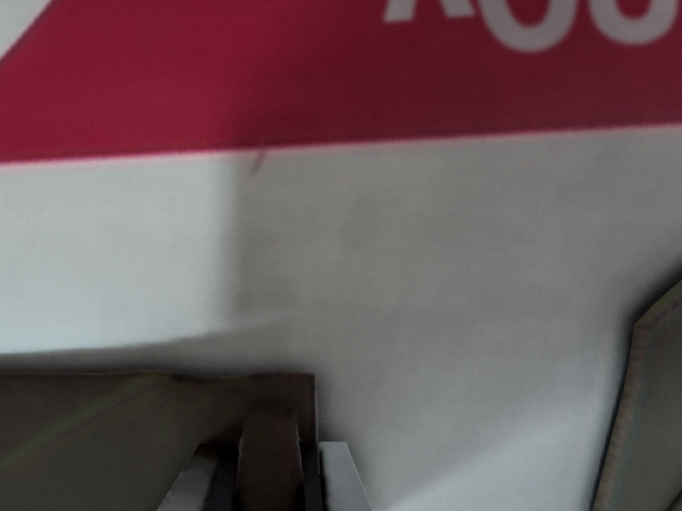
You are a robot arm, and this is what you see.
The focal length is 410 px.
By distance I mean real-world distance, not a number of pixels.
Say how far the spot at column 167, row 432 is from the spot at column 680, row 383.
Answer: 3.5 inches
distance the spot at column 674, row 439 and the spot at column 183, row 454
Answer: 3.3 inches
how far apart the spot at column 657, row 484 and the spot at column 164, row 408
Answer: 3.4 inches
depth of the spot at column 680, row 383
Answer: 3.2 inches
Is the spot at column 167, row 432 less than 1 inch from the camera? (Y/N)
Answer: N
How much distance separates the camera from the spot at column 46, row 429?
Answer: 2.6 inches
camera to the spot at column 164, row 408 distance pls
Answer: 2.5 inches
